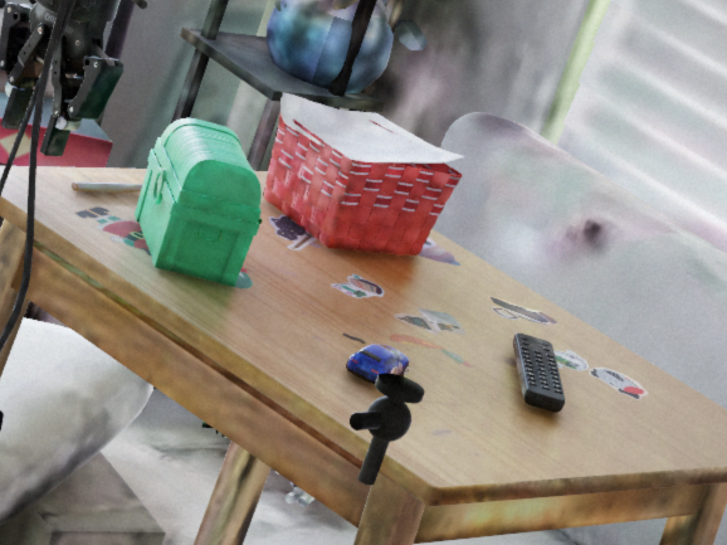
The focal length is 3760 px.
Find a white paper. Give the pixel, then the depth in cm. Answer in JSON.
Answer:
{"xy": [322, 118], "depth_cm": 344.3}

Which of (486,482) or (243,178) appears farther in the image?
(243,178)

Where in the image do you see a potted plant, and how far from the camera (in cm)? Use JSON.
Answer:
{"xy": [307, 9], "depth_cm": 500.6}

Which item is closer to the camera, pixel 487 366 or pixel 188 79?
pixel 487 366

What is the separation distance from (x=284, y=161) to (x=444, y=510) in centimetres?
53.0

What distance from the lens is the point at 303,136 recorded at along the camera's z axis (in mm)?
3391

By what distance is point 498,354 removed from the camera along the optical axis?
324.7 centimetres

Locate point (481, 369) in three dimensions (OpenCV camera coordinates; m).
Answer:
(0.100, 0.082, 3.192)

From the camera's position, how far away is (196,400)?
10.159ft

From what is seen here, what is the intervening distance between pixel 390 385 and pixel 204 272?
106.9cm

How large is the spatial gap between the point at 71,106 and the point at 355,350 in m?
0.33

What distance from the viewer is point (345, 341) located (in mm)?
3142

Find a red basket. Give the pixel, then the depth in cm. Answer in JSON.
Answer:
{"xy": [337, 196], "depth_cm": 335.3}

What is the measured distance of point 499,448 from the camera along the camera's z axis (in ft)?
9.90

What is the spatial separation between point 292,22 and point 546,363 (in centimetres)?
185.8

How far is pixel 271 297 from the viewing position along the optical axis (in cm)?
318.7

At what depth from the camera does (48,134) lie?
3247mm

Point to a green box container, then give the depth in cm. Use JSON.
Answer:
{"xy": [180, 204], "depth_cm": 313.7}

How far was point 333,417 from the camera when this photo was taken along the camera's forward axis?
295.8cm

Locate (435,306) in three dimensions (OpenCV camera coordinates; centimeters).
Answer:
(6.4, 3.0, 331.7)

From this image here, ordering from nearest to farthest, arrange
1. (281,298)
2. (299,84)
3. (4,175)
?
(4,175), (281,298), (299,84)

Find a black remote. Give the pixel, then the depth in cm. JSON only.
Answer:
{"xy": [537, 379], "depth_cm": 316.8}
